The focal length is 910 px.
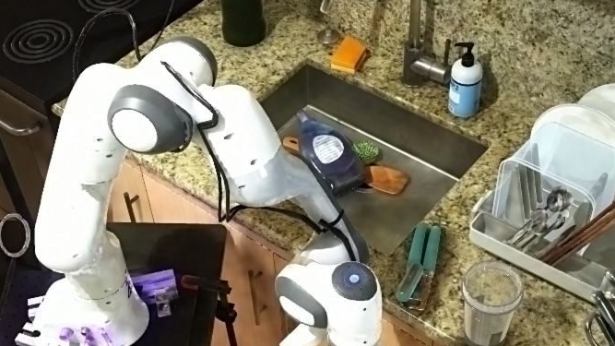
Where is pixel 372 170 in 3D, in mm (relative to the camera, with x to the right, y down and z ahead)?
(154, -6, 2160)

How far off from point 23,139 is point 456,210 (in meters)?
1.157

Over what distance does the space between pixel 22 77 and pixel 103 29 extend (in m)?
0.251

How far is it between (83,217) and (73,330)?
13.30 inches

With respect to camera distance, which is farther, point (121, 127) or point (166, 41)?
point (166, 41)

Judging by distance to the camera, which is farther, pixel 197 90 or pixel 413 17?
pixel 413 17

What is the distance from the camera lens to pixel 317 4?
2284 mm

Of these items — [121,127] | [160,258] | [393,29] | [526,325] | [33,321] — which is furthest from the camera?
[393,29]

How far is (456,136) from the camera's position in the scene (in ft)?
6.734

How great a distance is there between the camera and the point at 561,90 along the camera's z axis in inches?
76.67

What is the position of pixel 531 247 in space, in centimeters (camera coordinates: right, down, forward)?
(41.7, 13.9, 170.7)

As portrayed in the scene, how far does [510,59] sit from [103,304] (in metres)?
1.000

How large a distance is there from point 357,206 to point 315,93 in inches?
13.80

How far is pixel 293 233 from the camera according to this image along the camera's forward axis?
183.5 cm

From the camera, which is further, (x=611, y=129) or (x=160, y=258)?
(x=160, y=258)

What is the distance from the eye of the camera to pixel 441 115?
2062 millimetres

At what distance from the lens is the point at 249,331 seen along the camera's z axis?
227.8 cm

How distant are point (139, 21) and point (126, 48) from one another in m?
0.098

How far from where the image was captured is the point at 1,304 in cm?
184.5

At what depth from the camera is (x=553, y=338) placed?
163.7cm

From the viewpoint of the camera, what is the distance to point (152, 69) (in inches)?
50.48

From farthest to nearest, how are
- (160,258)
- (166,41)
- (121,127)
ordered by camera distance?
(160,258), (166,41), (121,127)

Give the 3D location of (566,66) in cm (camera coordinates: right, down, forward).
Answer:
(53.5, -21.9, 190.2)
